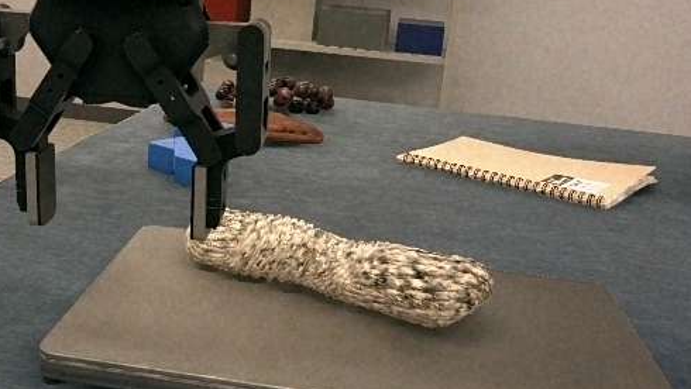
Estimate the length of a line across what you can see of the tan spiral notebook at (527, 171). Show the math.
True size ≈ 22.4 cm
Opposite edges: (406, 153), (638, 189)
Apparent size = sqrt((638 - 406)^2 + (189 - 153)^2) = 235 px
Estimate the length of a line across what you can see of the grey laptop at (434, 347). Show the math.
True size ≈ 30.2 cm
Opposite edges: (83, 294), (669, 383)
Apparent size = sqrt((669 - 83)^2 + (383 - 294)^2) = 593 px
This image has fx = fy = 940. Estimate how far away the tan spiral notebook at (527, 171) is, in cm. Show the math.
Distance from the camera = focal length * true size / apparent size = 940 * 22.4 / 235 = 89.6 cm
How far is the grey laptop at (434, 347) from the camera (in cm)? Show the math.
Distance from the camera = focal length * true size / apparent size = 940 * 30.2 / 593 = 47.9 cm
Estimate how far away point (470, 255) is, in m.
0.69
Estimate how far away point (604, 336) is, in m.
0.51
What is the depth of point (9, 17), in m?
0.44
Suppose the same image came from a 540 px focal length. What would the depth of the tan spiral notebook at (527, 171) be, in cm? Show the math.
Distance from the camera = focal length * true size / apparent size = 540 * 22.4 / 235 = 51.5 cm
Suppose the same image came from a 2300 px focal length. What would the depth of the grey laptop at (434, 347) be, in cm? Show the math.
Distance from the camera = focal length * true size / apparent size = 2300 * 30.2 / 593 = 117.1 cm
